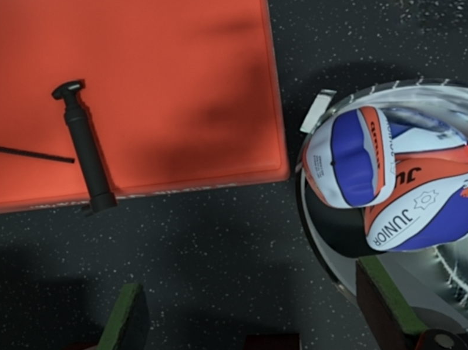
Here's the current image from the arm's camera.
Input: How far past the fingertips, in the pointing direction, is the black hand pump seen at (92, 157)? Don't use digits.
Output: Three hundred forty-eight millimetres.
Input: Is the black hand pump seen at (92, 157) left or right of the gripper, and by how much? Don't use digits.
Output: Two hundred eleven millimetres left.
Input: left or right to line up w/ the spot at pixel (166, 182)?
Output: Left.
Input: How much more forward travel do the fingers need to be level with the spot at pixel (187, 118)? Don't use digits.
Output: Three hundred seventy-four millimetres.
